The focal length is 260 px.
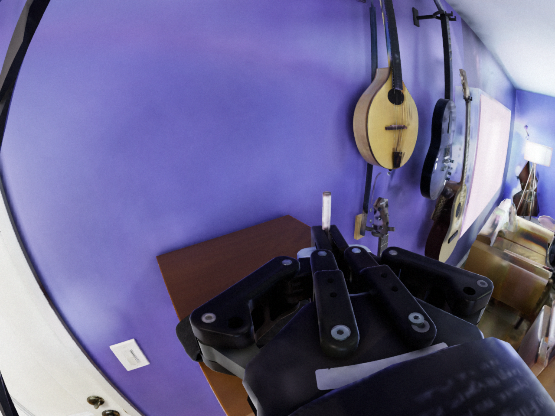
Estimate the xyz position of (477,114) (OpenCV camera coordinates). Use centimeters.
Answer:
(118.2, -55.3, 111.7)

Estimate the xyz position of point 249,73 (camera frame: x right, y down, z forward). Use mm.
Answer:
(-65, -310, 532)

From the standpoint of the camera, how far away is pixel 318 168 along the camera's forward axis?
0.739 meters

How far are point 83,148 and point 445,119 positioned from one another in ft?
3.754

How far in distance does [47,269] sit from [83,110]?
13.88 inches

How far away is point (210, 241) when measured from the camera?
589mm

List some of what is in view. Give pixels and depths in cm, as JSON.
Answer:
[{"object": "thin white stick", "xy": [325, 221], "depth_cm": 15.3}, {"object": "dimmer", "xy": [136, 350], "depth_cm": 56.2}, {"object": "mandolin", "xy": [377, 144], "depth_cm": 67.6}, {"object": "black guitar", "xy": [442, 127], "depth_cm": 80.6}]

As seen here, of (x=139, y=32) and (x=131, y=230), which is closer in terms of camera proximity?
(x=139, y=32)

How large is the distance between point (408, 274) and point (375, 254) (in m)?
1.076

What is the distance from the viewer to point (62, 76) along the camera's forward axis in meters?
0.314

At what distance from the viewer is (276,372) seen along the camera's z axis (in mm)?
61

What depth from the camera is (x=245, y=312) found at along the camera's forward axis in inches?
3.33

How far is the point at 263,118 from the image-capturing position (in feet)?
1.938

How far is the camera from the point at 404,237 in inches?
48.95

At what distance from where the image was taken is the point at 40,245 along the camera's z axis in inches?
14.73

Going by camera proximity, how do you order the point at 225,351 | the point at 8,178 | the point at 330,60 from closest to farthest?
the point at 225,351
the point at 8,178
the point at 330,60

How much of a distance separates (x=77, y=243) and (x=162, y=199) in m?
0.220

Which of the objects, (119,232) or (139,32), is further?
(119,232)
